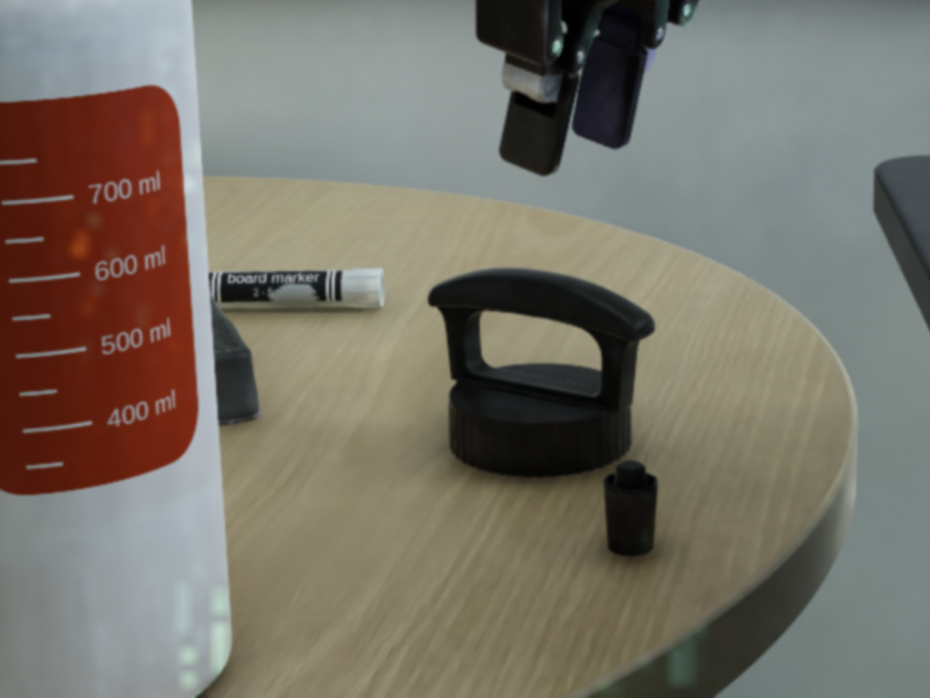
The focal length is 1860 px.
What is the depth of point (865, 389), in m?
1.215
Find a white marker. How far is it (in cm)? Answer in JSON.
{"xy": [310, 294], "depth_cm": 86.4}
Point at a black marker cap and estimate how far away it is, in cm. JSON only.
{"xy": [628, 497], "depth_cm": 59.6}
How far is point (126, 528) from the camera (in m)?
0.484
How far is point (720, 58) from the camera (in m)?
1.153
